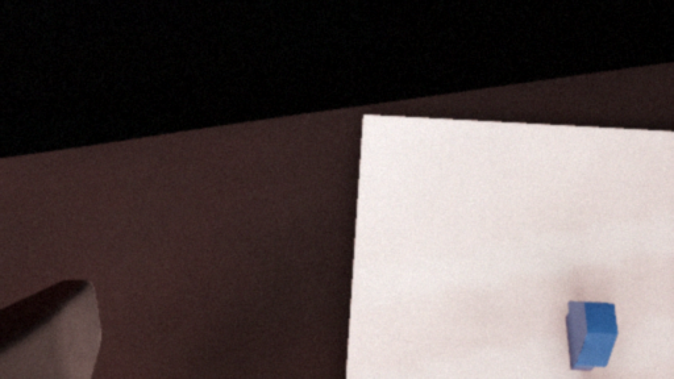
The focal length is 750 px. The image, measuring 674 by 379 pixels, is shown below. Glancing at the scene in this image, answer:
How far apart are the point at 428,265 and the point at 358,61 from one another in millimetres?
617

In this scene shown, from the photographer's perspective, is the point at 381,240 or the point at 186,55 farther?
the point at 186,55

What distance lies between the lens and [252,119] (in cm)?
92.6

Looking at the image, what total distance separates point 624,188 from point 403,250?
0.086 metres

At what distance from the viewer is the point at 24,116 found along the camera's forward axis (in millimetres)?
838

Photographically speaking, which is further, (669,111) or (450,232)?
(669,111)

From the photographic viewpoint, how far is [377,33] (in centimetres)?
82.0

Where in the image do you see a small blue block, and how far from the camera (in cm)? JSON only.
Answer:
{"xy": [587, 334], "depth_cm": 22.7}

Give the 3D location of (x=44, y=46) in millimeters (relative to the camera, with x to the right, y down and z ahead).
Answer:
(-291, -142, 749)

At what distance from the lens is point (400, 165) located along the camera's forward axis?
0.284 metres

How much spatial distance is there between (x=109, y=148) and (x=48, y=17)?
0.483 metres

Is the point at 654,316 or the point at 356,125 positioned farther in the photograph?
the point at 356,125

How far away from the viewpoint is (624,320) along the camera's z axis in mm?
255

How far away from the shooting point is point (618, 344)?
251mm

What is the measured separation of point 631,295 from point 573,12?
66.0cm

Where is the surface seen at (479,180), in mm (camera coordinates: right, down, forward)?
(53, -3, 281)

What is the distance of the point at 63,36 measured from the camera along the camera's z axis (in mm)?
742

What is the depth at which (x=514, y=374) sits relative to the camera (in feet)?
0.807
